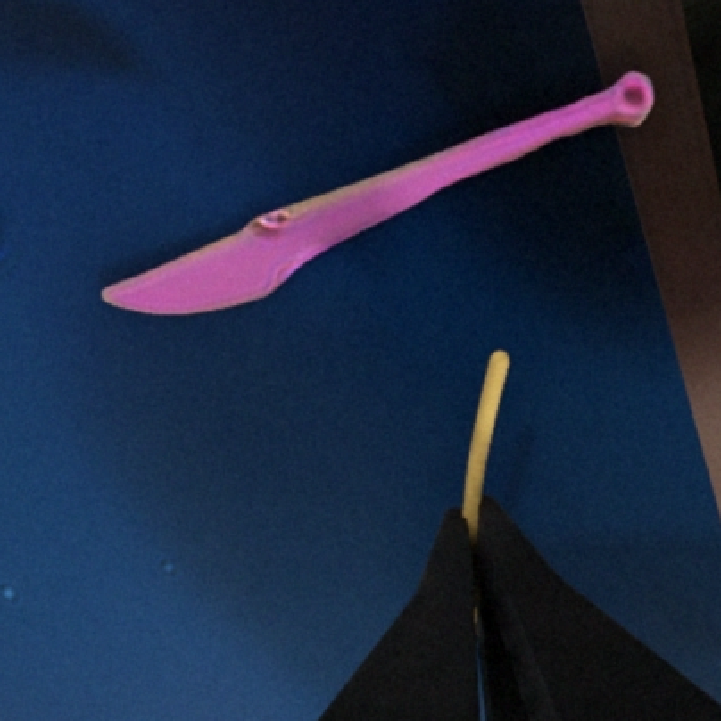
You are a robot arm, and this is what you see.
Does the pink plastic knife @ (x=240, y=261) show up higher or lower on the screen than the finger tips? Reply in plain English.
In the photo, the pink plastic knife @ (x=240, y=261) appears higher than the finger tips.
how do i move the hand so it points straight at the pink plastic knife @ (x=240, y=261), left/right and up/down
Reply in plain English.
4.3 cm to the left and 4.2 cm up, then it's aligned.
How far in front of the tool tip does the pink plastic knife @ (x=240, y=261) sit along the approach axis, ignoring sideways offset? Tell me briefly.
2.7 cm ahead.
